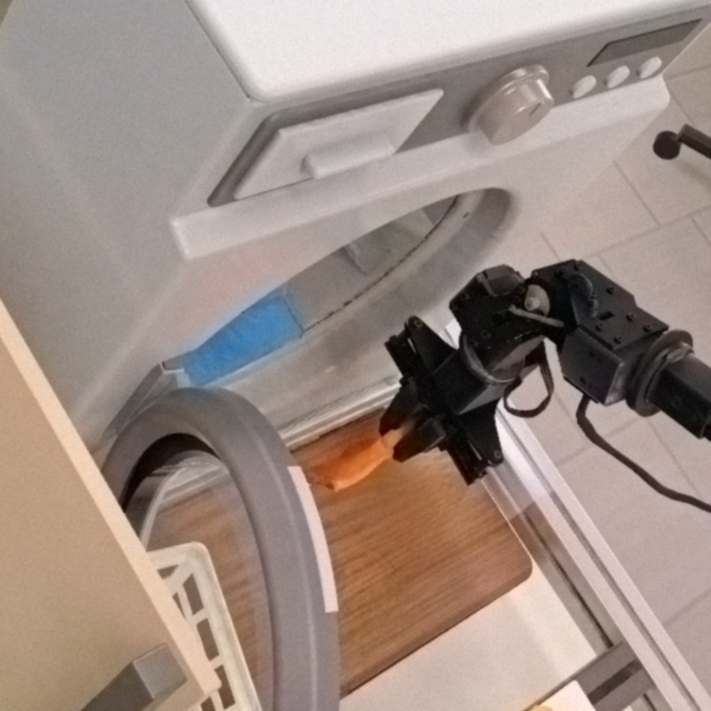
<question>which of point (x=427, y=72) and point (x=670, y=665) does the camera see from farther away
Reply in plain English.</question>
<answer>Point (x=670, y=665) is farther.</answer>
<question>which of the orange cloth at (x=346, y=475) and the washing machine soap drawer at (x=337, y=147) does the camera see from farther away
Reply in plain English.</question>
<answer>The orange cloth is farther.</answer>
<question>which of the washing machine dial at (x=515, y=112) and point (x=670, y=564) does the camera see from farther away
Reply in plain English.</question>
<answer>Point (x=670, y=564) is farther.</answer>
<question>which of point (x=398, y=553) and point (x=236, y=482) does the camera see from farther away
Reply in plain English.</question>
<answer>Point (x=398, y=553) is farther.</answer>
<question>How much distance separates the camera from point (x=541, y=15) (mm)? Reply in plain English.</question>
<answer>Point (x=541, y=15) sits about 698 mm away.</answer>
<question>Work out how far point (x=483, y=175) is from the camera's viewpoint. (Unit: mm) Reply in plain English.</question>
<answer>Roughly 798 mm from the viewpoint.</answer>
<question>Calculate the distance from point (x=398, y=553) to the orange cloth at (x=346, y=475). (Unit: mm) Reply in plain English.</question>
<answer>~235 mm</answer>
